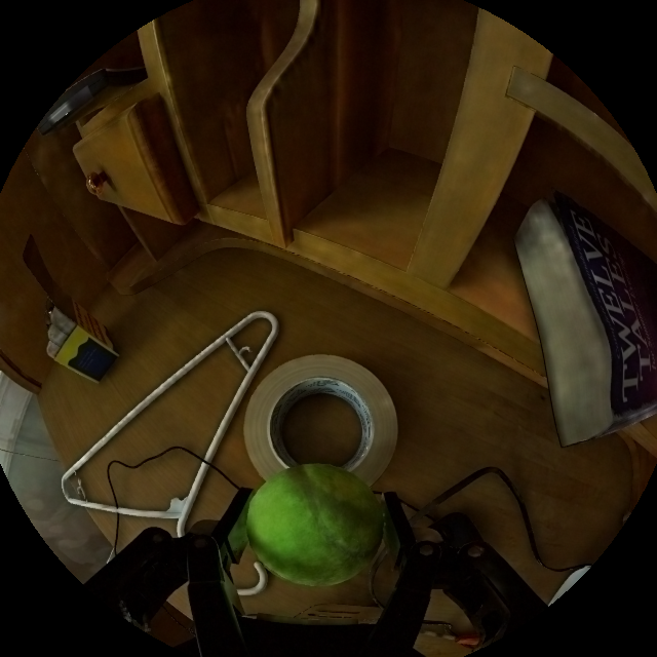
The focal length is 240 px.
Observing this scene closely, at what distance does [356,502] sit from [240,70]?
0.731ft

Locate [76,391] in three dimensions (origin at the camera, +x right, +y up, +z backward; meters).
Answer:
(-0.373, -0.094, -0.215)

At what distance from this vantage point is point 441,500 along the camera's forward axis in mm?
149

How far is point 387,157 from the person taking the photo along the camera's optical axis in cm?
15.1

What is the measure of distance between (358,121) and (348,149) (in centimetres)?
2.0

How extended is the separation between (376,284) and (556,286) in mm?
83

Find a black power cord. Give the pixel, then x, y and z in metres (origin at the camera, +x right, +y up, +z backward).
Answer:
(458, 485), at (0.108, -0.130, -0.154)

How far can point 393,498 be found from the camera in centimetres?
9.2

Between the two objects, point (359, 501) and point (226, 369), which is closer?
point (359, 501)

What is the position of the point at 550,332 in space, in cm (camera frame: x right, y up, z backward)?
(9.2, -0.1, -7.2)

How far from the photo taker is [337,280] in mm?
293

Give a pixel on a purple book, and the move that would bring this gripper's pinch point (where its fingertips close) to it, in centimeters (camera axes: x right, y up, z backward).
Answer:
[561,250], offset (10.2, 12.1, 4.1)

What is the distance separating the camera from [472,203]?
5.6 cm

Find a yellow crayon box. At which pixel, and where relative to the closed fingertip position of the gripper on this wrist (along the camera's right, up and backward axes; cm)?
[90, 341], offset (-28.0, 7.4, -8.9)

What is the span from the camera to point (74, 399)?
0.684 feet

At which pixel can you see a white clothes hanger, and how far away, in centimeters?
[178,507], 16.3 centimeters

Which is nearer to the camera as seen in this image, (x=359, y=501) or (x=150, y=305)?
(x=359, y=501)

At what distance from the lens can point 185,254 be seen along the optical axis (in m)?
0.30

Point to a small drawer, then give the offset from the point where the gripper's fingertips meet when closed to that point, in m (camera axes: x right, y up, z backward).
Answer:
[145, 145], offset (-0.085, 0.180, 0.033)

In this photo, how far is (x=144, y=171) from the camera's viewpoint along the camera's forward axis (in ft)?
0.29

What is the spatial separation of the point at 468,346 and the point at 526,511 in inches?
8.39

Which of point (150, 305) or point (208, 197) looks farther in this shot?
point (150, 305)
